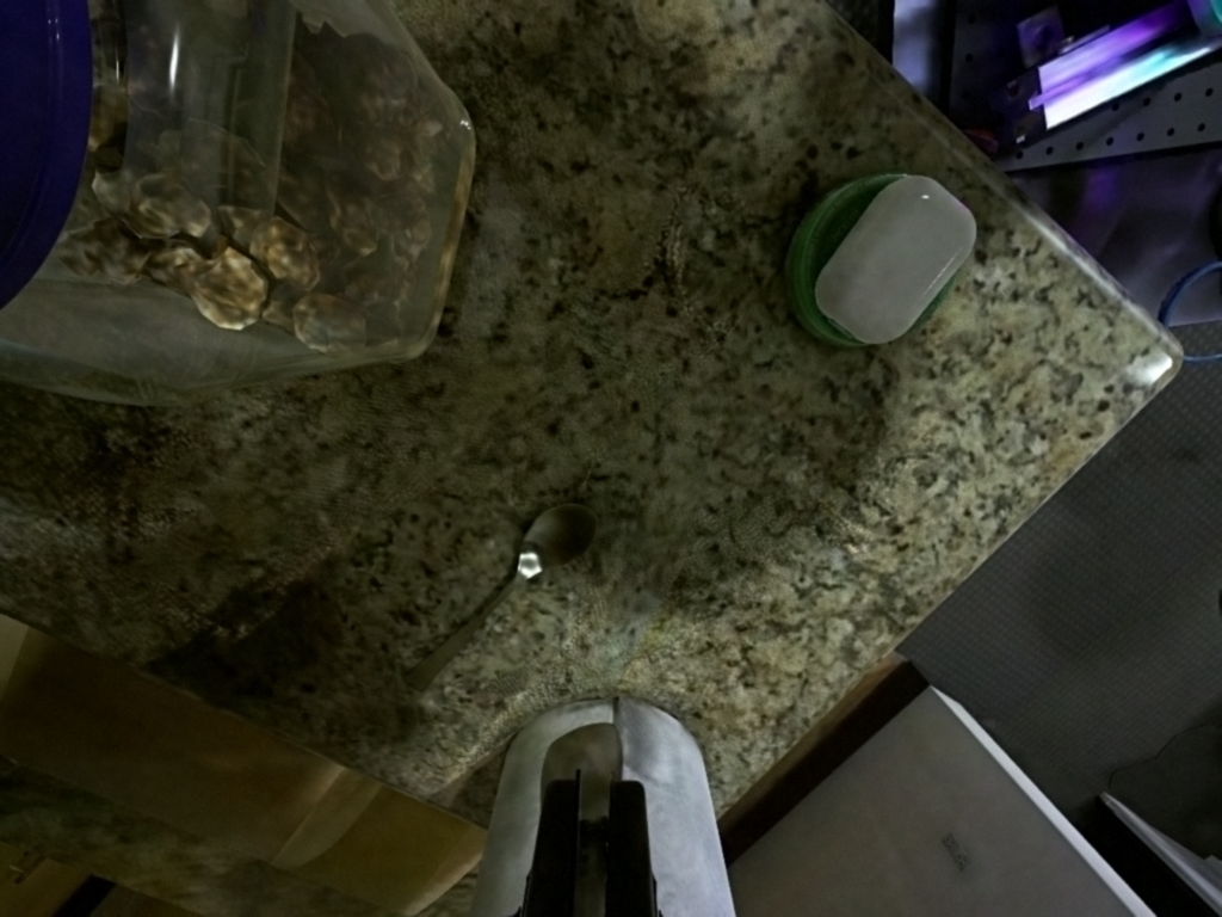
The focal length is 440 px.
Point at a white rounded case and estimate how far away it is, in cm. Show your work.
Position in the image: (902, 266)
Edges: (853, 228), (936, 294)
Size in the image = sqrt((936 - 853)^2 + (294 - 228)^2) = 106 px
Physical size: about 4.4 cm
Depth = focal length * physical size / size in the image = 440 * 4.4 / 106 = 18.3 cm
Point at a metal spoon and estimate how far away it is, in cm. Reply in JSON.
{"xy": [551, 551], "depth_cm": 24.7}
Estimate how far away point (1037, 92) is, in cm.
33.5
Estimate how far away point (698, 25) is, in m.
0.183
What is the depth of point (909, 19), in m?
0.366
